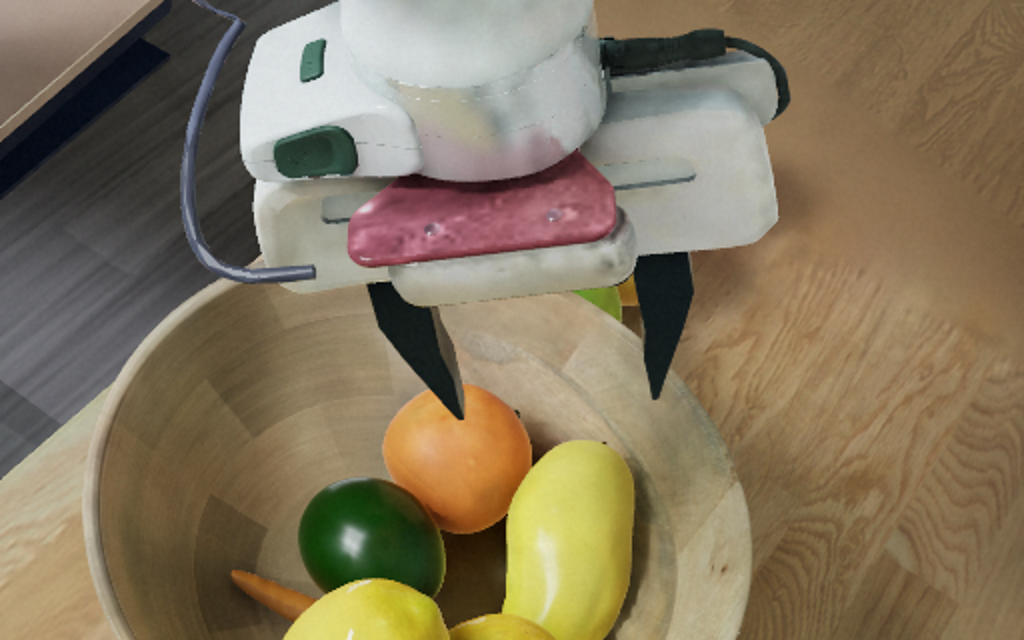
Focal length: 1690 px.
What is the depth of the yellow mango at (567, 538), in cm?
85.2
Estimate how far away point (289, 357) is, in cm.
88.6
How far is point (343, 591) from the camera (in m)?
0.730
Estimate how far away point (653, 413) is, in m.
0.878
